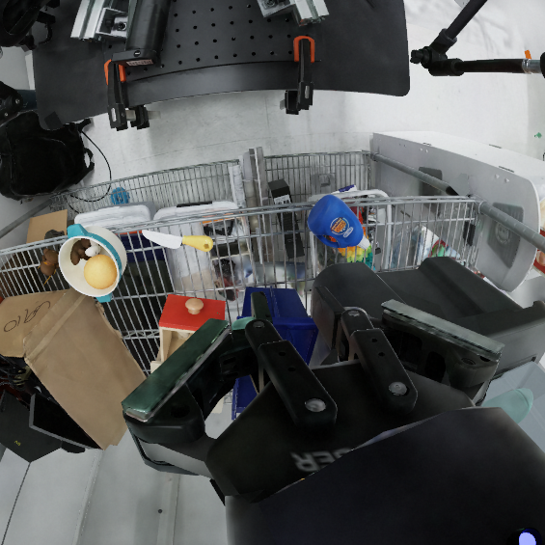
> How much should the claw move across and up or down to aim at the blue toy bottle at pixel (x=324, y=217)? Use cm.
right: 11.9 / up: 1.4
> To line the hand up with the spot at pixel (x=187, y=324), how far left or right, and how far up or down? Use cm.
left: 10.7 / down: 16.9
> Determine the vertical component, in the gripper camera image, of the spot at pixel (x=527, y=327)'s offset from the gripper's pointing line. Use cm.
down: 9.0
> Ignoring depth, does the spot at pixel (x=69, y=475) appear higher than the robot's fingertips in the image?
nope
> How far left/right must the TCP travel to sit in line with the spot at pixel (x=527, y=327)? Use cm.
right: 37.1
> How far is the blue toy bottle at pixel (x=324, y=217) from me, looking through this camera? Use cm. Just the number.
45.0
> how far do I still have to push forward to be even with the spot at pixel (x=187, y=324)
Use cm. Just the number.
29.5
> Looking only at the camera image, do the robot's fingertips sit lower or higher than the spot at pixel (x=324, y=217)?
lower
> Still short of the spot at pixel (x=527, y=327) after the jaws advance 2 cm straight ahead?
yep
